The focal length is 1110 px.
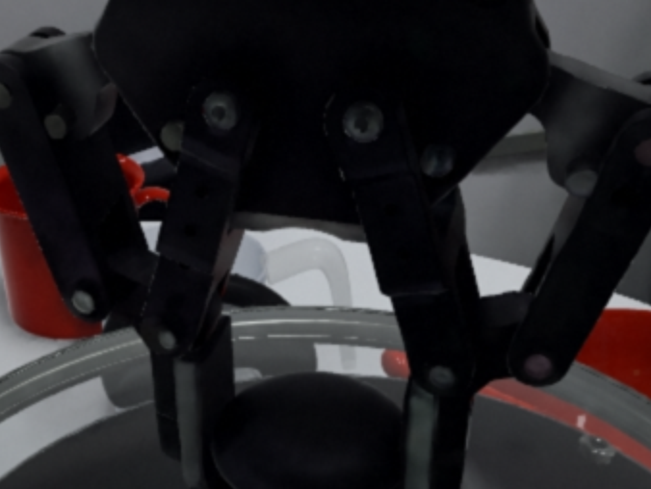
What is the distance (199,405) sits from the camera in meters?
0.241

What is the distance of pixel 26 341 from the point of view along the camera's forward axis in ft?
1.993

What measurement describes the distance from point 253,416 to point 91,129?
0.072 metres

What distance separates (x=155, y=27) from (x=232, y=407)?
0.298 ft

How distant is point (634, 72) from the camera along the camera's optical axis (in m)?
1.265

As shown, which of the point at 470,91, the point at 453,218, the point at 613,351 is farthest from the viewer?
the point at 613,351

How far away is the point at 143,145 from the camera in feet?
3.648

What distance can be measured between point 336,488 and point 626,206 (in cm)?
8.3

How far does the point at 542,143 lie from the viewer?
1.265 m

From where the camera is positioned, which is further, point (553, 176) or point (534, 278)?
point (534, 278)

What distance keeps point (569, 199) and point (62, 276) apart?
0.104m

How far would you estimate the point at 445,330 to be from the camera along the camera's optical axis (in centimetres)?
21.6

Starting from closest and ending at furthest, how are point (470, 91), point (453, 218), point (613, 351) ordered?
point (470, 91)
point (453, 218)
point (613, 351)

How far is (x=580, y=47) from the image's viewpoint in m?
1.229

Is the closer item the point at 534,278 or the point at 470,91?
the point at 470,91

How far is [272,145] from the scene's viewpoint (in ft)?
0.682

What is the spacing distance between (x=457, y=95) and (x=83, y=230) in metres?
0.081

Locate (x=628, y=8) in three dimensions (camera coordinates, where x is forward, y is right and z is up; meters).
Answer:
(1.226, 0.322, 0.251)

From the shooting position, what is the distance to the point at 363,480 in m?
0.233

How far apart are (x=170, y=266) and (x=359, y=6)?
0.219ft

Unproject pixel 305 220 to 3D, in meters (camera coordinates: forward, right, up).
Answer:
(0.214, -0.004, 0.005)

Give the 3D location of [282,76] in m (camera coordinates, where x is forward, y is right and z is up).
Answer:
(0.201, -0.008, 0.030)
